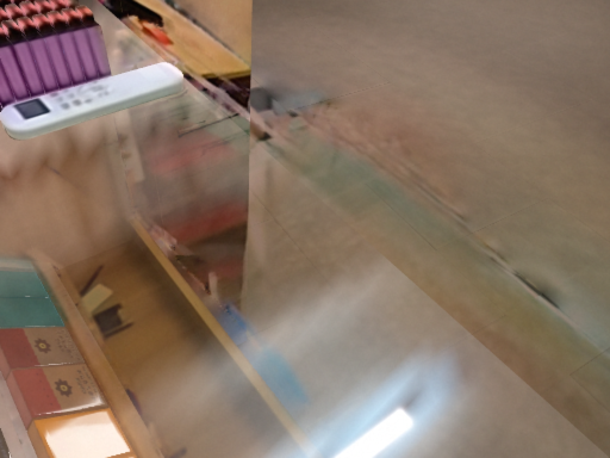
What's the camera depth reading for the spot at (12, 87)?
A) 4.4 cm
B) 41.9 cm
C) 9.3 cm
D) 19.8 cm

B

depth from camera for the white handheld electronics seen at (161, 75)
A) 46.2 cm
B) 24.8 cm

A

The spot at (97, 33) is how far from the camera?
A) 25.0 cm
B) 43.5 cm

B

